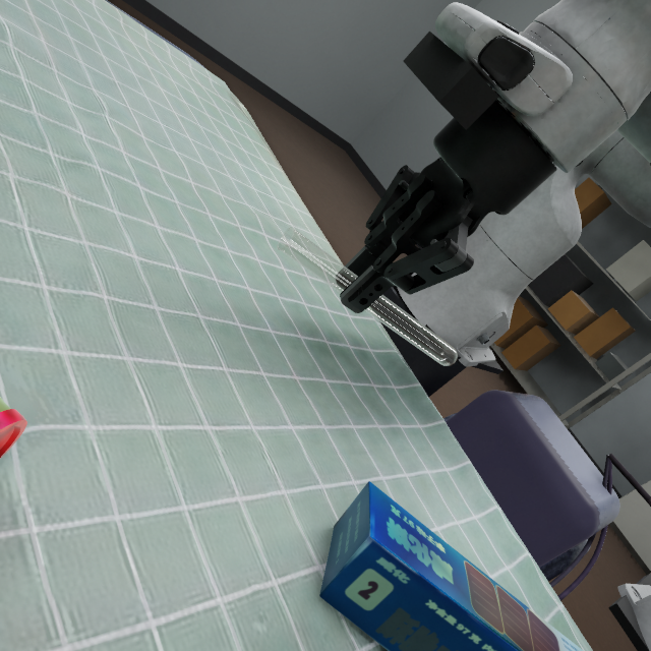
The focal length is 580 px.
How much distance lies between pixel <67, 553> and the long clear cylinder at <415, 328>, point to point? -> 12.6 inches
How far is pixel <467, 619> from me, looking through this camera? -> 12.5 inches
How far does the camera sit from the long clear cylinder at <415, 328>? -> 19.1 inches
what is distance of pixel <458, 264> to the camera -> 15.0 inches
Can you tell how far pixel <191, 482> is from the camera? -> 12.0 inches
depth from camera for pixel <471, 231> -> 15.4 inches
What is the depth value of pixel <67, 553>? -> 9.2 inches
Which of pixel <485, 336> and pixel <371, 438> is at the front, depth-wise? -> pixel <371, 438>
